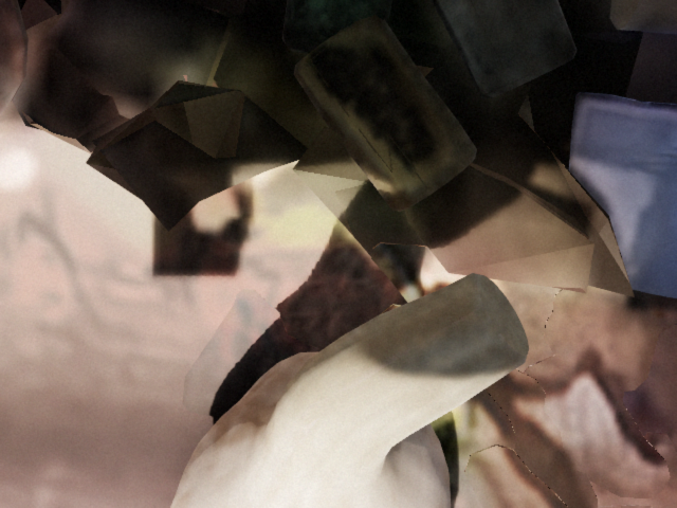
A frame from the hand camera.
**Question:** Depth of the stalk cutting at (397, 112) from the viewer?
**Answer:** 0.118 m

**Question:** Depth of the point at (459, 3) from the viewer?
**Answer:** 0.119 m

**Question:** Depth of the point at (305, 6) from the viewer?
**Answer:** 0.118 m

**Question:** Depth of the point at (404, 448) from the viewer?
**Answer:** 0.114 m

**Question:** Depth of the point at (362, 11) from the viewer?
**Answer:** 0.118 m

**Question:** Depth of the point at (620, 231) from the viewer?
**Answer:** 0.131 m

